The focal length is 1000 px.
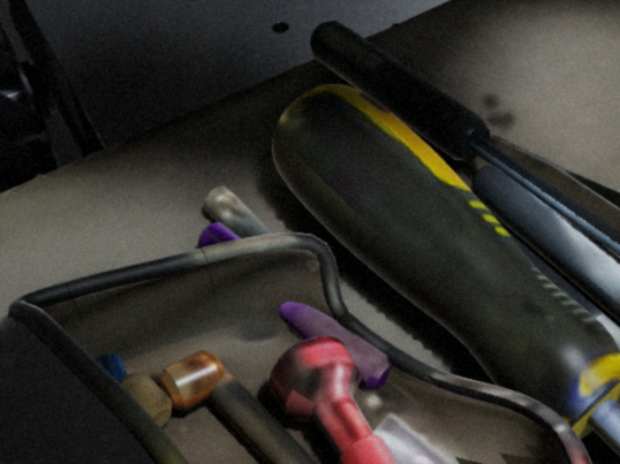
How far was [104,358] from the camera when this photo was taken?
23.6cm

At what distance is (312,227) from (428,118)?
4.5 centimetres

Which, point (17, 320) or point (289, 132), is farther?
point (289, 132)

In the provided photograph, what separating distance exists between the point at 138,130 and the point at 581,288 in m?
0.446

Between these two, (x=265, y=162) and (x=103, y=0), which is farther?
(x=103, y=0)

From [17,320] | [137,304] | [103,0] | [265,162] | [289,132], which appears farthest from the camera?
[103,0]

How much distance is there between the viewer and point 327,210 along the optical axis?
0.829 feet

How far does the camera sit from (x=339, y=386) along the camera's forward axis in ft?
0.727

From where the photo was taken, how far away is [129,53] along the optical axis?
70.3 cm

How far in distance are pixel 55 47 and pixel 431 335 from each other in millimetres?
533

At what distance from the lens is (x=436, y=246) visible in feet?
0.764

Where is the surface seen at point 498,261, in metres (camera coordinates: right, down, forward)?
(0.043, 0.007, 0.229)

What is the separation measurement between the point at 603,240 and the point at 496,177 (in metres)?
0.034

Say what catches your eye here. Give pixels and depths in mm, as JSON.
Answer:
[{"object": "long black screwdriver", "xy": [448, 128], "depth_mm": 275}, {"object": "small tools", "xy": [179, 389], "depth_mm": 228}]

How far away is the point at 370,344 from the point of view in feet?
0.780

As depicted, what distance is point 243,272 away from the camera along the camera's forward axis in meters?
0.242

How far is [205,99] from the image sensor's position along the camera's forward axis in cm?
66.7

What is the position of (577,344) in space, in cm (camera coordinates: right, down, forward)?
(5.8, 2.4, 21.5)
